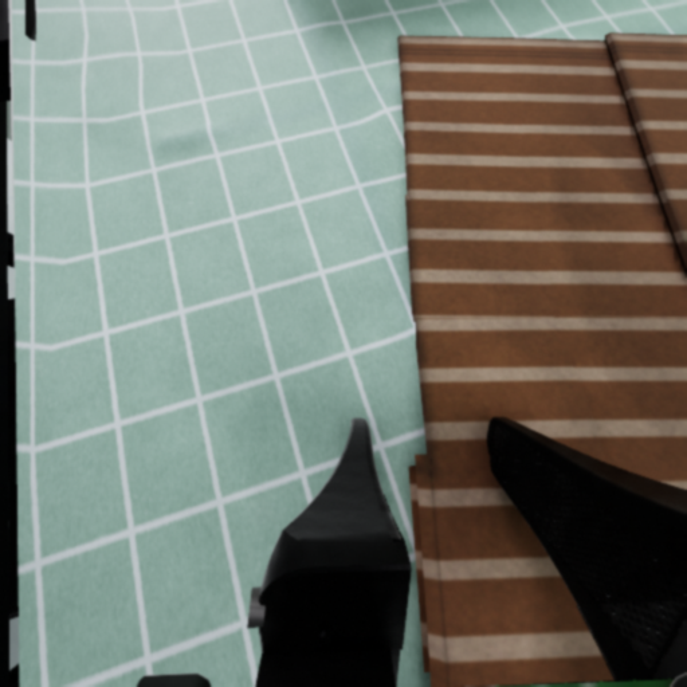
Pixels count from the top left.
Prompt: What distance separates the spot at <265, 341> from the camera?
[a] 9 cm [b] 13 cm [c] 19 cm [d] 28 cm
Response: b

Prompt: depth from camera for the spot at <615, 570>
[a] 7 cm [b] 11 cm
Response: a

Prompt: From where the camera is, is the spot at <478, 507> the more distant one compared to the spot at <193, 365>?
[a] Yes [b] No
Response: b

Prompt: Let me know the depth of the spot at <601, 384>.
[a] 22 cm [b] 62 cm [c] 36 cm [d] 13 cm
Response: d

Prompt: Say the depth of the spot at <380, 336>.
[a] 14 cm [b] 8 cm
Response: a

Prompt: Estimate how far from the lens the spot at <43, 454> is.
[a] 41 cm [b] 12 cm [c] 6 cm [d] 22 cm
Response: b

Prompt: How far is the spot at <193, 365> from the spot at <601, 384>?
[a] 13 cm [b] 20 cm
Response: b

